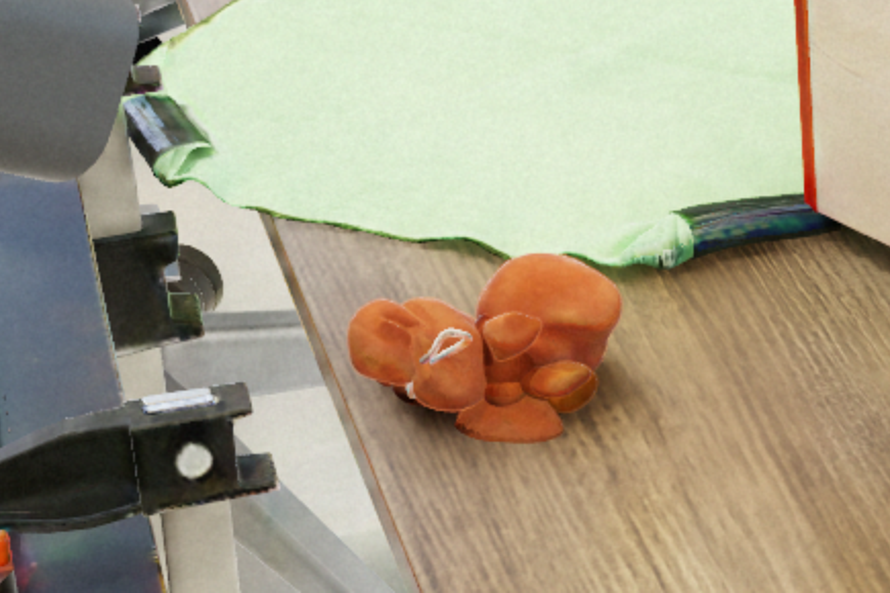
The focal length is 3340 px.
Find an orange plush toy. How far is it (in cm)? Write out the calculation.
Location: (539, 350)
Edge pixels: (392, 390), (619, 321)
Apparent size = √((619 − 392)² + (390 − 321)²) = 237 px
True size ≈ 7.2 cm
Distance from the camera = focal length × true size ÷ apparent size = 3340 × 7.2 ÷ 237 = 101.5 cm
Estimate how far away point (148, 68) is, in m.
1.121
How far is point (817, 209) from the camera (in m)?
1.049
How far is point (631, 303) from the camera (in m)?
1.018
